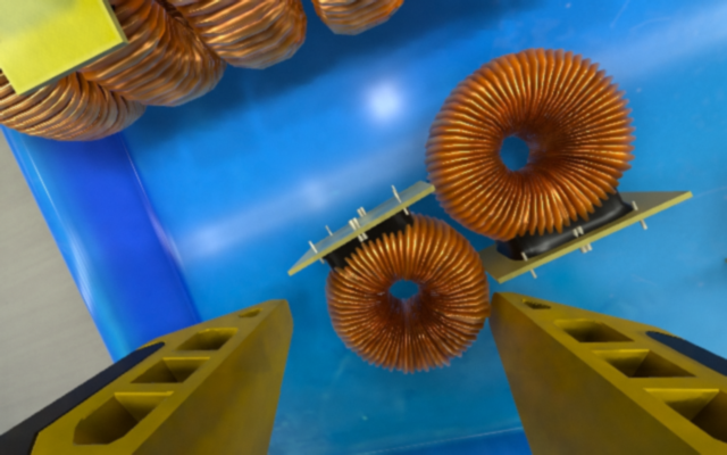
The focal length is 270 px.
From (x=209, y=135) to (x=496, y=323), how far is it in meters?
0.128

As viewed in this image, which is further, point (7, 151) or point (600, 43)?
point (7, 151)

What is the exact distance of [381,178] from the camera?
10.5 centimetres

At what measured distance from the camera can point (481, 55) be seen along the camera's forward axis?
0.094 m

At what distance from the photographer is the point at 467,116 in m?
0.073

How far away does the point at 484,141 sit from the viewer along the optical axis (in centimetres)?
7.4

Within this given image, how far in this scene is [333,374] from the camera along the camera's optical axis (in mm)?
122

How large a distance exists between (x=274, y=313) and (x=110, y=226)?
0.080 metres

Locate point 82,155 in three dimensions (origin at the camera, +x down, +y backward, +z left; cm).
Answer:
(-2.8, -10.4, 10.8)

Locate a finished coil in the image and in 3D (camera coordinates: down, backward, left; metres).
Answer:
(360,266), at (0.012, -0.082, 0.001)

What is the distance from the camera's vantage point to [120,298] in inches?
4.12

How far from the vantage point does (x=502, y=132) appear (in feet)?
0.248

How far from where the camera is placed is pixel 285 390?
126mm

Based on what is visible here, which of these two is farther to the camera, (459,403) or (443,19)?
(459,403)

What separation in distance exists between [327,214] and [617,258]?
0.110m

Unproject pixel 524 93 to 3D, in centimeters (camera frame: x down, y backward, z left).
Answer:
(-3.5, -7.1, -4.2)

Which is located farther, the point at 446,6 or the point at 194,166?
the point at 194,166

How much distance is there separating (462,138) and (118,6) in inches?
3.44
